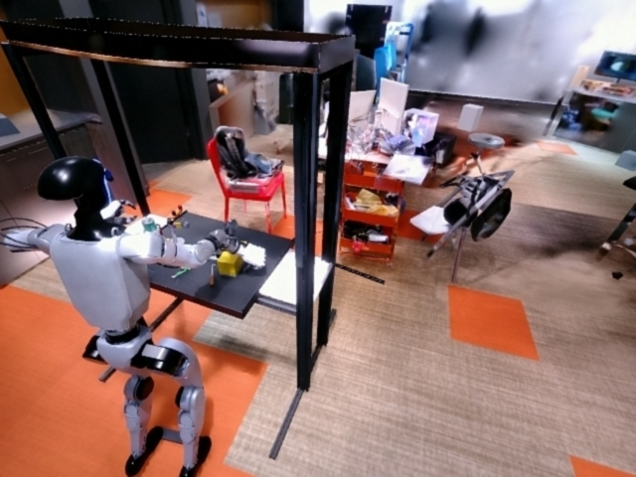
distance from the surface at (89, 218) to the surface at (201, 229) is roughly 77.2cm
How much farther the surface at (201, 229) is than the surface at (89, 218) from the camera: 77.2cm.
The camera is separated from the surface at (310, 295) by 115.3cm.
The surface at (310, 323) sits 125.4cm from the camera.
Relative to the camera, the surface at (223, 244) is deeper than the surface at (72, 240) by 33.3cm.
